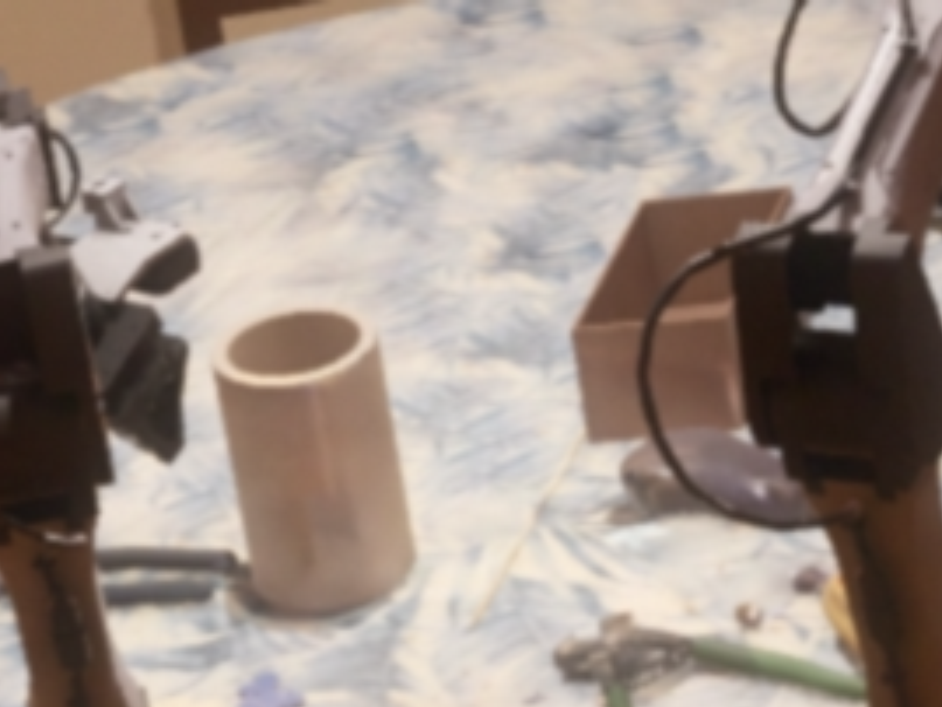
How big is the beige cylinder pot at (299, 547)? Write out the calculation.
Physical span: about 18.6 cm
Edges: (286, 305), (341, 608)
Span in pixels = sqrt((341 - 286)^2 + (608 - 305)^2) = 308 px
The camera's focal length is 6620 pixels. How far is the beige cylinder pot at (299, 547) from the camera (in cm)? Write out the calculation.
Depth = focal length * physical span / span in pixels = 6620 * 18.6 / 308 = 399.8 cm
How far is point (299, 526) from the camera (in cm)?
397.8
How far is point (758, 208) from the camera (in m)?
4.201
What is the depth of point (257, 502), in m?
3.984
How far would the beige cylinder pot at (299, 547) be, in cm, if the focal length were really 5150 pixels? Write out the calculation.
Depth = focal length * physical span / span in pixels = 5150 * 18.6 / 308 = 311.0 cm
